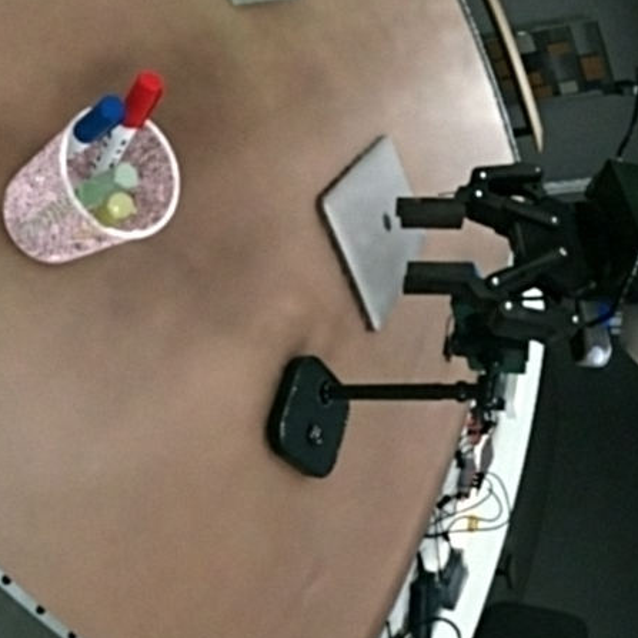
Input: Estimate how far from the lens the grey laptop near (370, 236) is. No need to be exact.
Output: 0.72m
Input: nearer the camera? the spot at (37, 397) or the black stand near (314, 398)
Output: the spot at (37, 397)
Input: Camera-to-spot at (404, 43) range? No need to be exact.
Output: 1.06m
Input: Please tell me whether the spot at (366, 358) or the pink pen holder near (117, 234) is farther from the camera.
Output: the spot at (366, 358)
Input: How far from the pink pen holder near (117, 234) is the grey laptop near (370, 236)? No need to be exact.
Output: 0.50m
Input: Who's closer to the camera, the spot at (216, 204) or the spot at (466, 448)?
Output: the spot at (216, 204)
Input: Which has the lower depth value, the spot at (144, 17) or the spot at (436, 476)?
Output: the spot at (144, 17)
